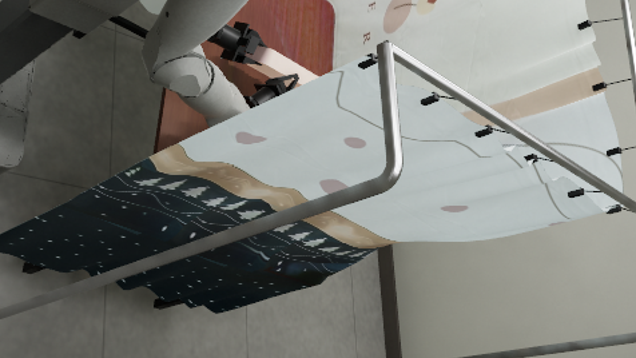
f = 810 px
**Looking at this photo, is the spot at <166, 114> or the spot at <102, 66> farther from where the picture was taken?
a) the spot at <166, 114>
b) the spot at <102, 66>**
b

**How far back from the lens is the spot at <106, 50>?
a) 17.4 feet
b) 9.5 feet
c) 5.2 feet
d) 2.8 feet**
b

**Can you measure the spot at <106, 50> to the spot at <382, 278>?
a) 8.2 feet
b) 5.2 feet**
b

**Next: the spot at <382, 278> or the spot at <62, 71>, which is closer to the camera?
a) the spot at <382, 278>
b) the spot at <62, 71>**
b

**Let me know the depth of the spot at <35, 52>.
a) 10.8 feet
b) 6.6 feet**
b

